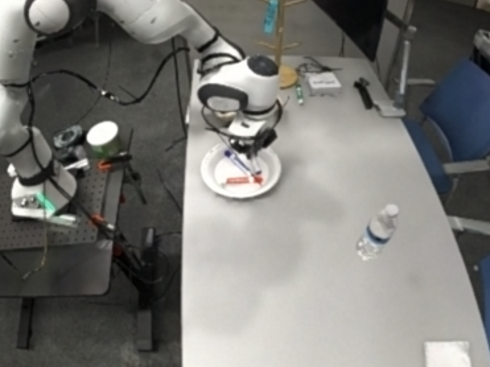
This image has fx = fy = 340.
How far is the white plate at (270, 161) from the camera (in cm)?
96.8
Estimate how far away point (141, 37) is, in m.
0.515
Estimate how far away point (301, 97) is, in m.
1.131
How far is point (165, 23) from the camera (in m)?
0.498
